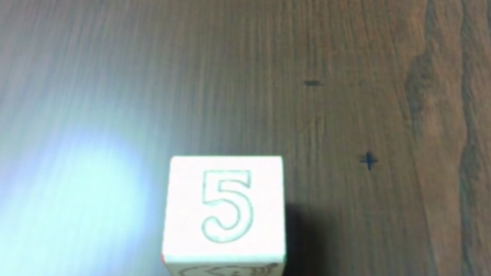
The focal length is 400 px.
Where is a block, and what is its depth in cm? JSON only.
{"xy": [219, 200], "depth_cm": 10.2}
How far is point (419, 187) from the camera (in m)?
0.138
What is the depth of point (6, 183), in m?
0.137
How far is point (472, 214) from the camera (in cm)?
13.4
